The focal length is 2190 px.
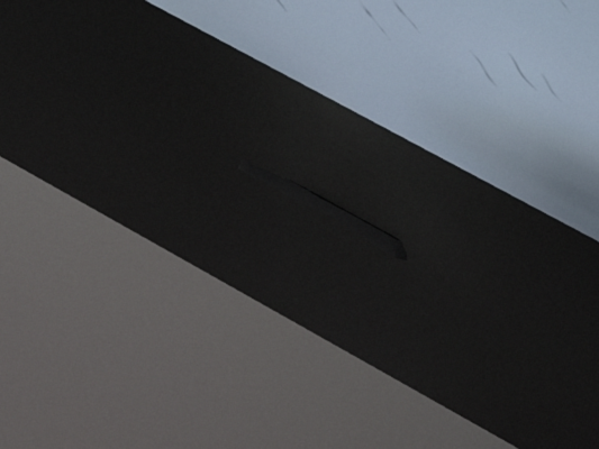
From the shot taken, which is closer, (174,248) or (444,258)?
(444,258)

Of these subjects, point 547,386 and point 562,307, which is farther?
point 547,386

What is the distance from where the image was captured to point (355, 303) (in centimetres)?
359.1

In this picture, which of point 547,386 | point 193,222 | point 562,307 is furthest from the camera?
point 193,222

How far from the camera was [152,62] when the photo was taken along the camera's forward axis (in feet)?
10.950

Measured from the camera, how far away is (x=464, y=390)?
3614mm

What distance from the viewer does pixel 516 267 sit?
320.6 centimetres

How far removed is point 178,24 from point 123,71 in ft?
0.779

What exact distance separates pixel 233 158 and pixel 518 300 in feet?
1.670

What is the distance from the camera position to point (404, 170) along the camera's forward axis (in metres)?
3.168

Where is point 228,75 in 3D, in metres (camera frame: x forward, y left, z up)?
(3.239, 0.105, 0.221)

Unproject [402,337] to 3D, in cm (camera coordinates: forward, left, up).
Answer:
(359.0, -17.0, -18.6)

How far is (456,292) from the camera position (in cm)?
336.7

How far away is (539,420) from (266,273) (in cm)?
52.3

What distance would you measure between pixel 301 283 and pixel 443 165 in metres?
0.610

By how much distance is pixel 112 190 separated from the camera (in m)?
3.773

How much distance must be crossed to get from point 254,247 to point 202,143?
0.861ft

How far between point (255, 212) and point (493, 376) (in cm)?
46.6

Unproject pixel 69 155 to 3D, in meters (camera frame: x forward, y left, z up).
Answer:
(3.762, 0.397, 0.119)

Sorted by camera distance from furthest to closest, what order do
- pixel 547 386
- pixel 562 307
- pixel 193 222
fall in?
pixel 193 222 > pixel 547 386 > pixel 562 307

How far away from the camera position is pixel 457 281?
333.7cm

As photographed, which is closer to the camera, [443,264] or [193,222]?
[443,264]

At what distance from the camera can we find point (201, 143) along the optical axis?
135.95 inches
